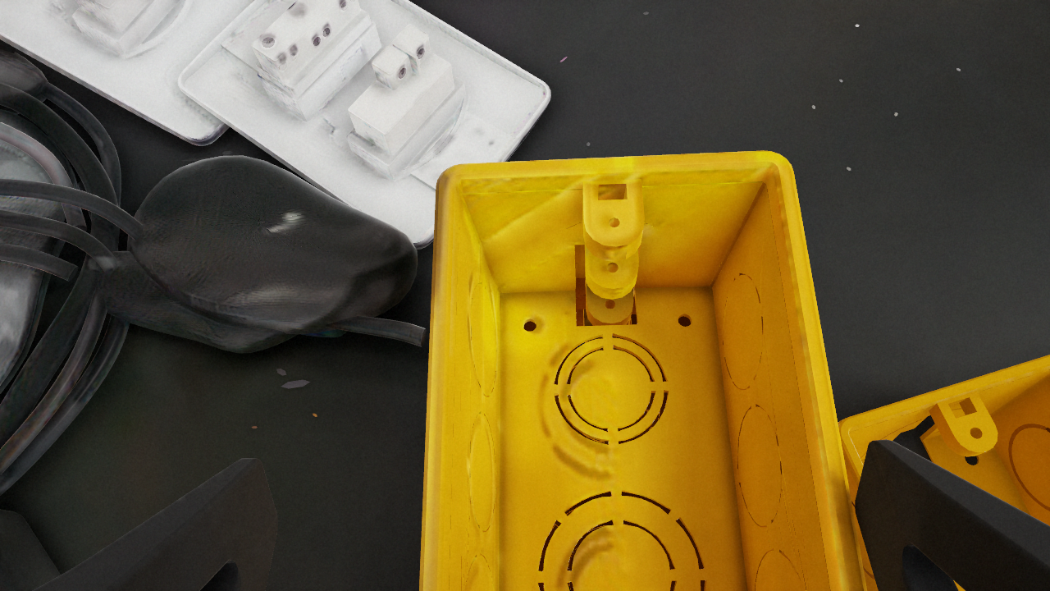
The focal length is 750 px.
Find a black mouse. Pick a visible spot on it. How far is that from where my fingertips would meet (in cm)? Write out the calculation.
Where the fingertips would meet: pixel (561, 480), depth: about 11.3 cm
Black mouse: pixel (308, 262), depth: about 22.4 cm
Ahead = object depth - fingertip depth = 22.4 - 11.3 = 11.1 cm
Right of the fingertips: about -7.1 cm
Down from the fingertips: about -3.8 cm
Straight-line distance = sqrt(ahead^2 + right^2 + down^2) = sqrt(11.1^2 + (-7.1)^2 + (-3.8)^2) = 13.7 cm
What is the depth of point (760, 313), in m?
0.147
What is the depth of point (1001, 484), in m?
0.218
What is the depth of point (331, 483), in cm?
23.1
